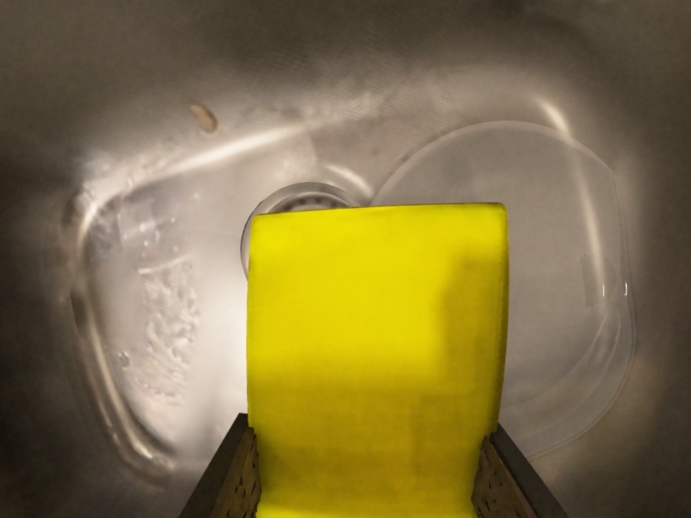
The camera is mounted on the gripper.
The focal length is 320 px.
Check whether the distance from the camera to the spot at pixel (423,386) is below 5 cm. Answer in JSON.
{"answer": false}
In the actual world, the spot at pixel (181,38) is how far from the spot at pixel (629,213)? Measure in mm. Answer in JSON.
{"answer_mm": 272}
